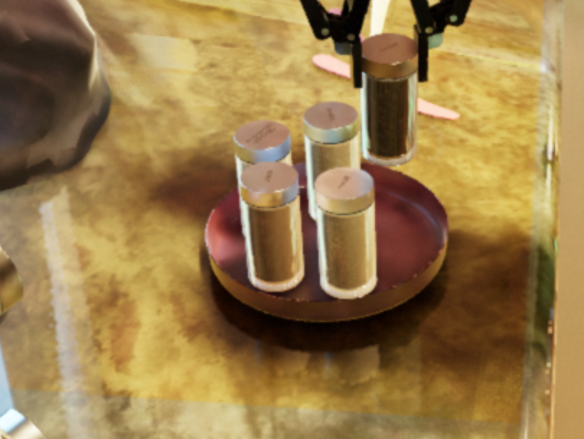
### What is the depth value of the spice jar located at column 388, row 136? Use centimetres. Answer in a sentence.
The distance between the lens and the spice jar located at column 388, row 136 is 107.1 centimeters.

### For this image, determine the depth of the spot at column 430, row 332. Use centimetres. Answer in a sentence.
In this image, the depth of the spot at column 430, row 332 is roughly 106.4 centimeters.

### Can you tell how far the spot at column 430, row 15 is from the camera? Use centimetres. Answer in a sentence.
Along the camera's viewing axis, the spot at column 430, row 15 is 102.4 centimeters out.

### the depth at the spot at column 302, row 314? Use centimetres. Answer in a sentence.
From where the picture was taken, the spot at column 302, row 314 is about 107.3 centimeters away.

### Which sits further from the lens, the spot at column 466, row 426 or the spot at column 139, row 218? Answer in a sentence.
Of the spot at column 139, row 218 and the spot at column 466, row 426, the camera is farther from the spot at column 139, row 218.

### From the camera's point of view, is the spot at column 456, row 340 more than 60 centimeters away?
yep

